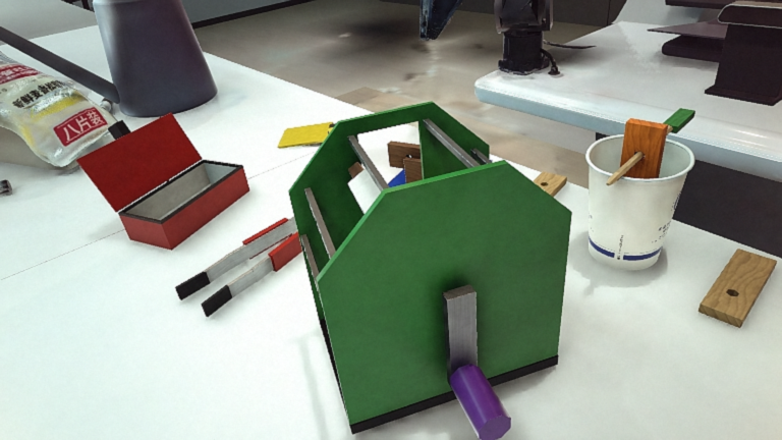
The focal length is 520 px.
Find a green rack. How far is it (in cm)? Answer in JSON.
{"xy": [485, 249], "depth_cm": 26.4}
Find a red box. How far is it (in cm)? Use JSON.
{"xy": [157, 159], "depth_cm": 54.3}
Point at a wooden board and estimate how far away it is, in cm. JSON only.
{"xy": [730, 296], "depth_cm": 35.7}
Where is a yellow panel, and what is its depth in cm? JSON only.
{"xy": [304, 135], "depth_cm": 68.5}
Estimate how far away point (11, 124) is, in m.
0.635
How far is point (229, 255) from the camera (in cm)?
44.8
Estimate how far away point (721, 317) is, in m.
0.348
